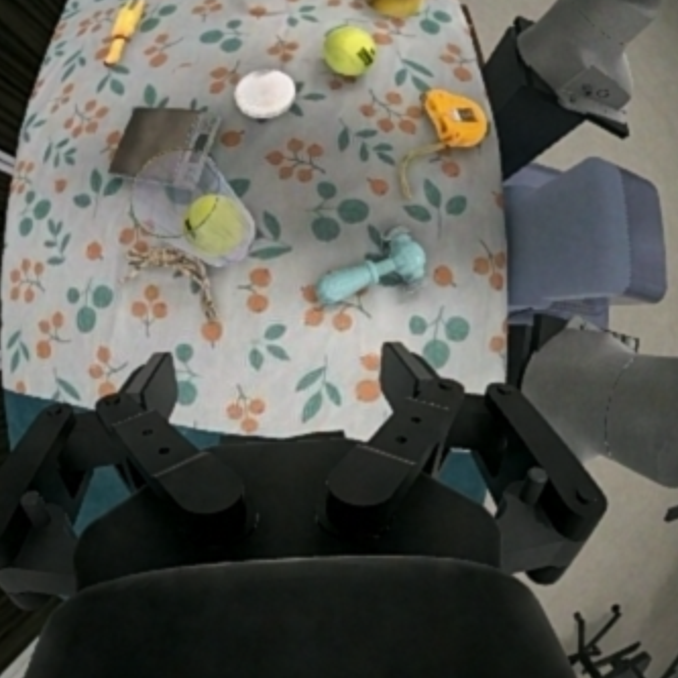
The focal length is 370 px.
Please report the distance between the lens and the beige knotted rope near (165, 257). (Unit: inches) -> Around 15 inches
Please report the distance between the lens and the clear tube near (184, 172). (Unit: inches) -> Around 11 inches
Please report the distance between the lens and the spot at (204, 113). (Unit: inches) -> Around 15 inches
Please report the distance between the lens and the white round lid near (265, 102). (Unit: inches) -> Around 15 inches
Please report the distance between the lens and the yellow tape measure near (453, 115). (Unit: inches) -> Around 15 inches
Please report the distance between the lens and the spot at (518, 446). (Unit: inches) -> Around 3 inches
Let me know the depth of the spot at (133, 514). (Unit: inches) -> Around 2 inches
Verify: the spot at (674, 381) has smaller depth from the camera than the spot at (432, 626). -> No
